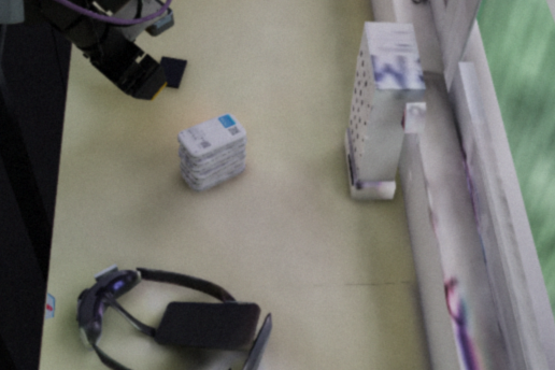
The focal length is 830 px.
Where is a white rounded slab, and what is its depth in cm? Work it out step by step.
Position in the image: (194, 142)
Opposite edges: (184, 146), (239, 123)
Size in pixels = √((239 − 184)² + (146 − 123)²) = 60 px
Physical size ≈ 10.2 cm
Distance from the camera = focal length × physical size / size in pixels = 830 × 10.2 / 60 = 141.1 cm
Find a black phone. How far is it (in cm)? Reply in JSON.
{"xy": [194, 328], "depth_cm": 120.5}
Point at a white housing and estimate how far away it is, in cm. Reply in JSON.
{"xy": [389, 187], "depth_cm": 139.1}
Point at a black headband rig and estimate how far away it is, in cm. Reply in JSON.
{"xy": [88, 303], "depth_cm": 119.2}
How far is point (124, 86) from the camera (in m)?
1.154
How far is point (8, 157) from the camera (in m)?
1.722
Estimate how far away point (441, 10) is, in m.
1.411
